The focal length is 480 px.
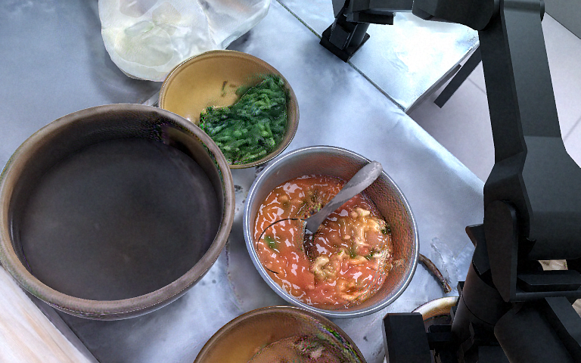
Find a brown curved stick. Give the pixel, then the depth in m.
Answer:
(424, 259), 0.684 m

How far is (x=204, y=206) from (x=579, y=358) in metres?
0.39

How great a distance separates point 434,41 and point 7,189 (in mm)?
748

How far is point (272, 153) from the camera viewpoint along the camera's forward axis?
0.64 meters

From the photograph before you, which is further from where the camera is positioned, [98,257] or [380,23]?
[380,23]

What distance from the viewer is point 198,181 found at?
1.894ft

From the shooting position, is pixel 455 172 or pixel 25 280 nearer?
pixel 25 280

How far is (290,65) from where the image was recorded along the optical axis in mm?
800

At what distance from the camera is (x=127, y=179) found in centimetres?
55.9

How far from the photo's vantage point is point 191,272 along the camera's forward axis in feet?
1.53

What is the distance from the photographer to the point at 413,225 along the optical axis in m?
0.63

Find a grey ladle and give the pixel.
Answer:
(371, 170)

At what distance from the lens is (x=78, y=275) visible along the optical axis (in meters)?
0.50

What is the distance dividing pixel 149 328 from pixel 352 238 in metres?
0.28

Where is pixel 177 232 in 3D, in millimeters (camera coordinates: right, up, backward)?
(-128, -58, -544)

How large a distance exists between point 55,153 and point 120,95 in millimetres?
192

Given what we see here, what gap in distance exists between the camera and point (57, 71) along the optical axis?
2.294 feet

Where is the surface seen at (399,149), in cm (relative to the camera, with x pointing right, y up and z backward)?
(17.4, 5.2, -77.0)

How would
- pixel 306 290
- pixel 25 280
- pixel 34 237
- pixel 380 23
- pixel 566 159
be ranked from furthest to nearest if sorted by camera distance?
1. pixel 380 23
2. pixel 306 290
3. pixel 34 237
4. pixel 25 280
5. pixel 566 159
